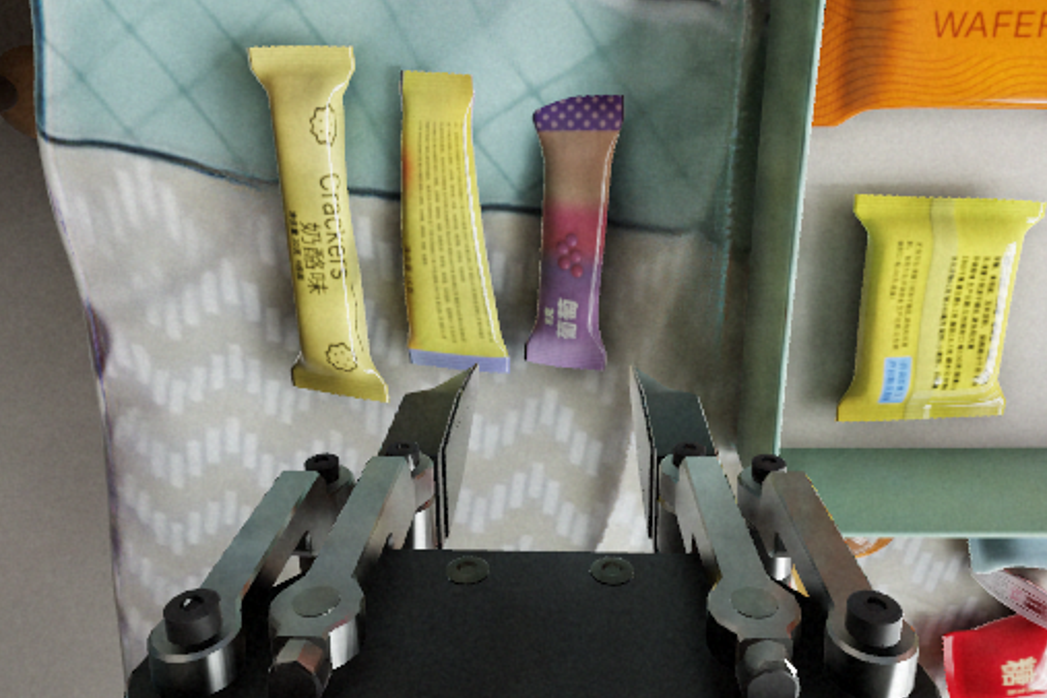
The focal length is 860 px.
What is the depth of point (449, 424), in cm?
16.7
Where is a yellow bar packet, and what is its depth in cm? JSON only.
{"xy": [438, 261], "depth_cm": 29.1}
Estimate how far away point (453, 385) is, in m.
0.187
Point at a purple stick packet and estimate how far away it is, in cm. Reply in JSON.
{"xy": [568, 312], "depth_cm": 29.8}
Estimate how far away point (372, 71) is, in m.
0.282
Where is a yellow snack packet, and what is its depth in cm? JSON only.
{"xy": [946, 327], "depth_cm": 29.1}
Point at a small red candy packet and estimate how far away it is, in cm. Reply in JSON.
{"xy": [1019, 653], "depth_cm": 34.8}
